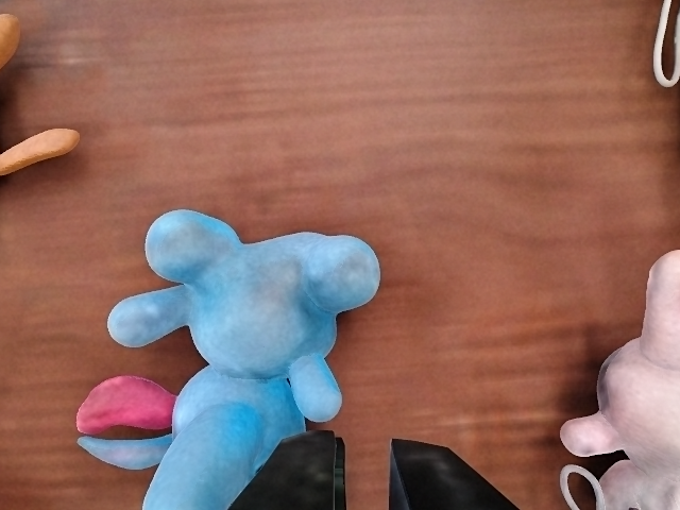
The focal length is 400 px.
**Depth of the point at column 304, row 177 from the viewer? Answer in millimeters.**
125 mm

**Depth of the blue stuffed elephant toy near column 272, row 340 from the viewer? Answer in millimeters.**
92 mm

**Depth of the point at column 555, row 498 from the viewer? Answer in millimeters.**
124 mm

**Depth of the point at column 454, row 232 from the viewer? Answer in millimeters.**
125 mm

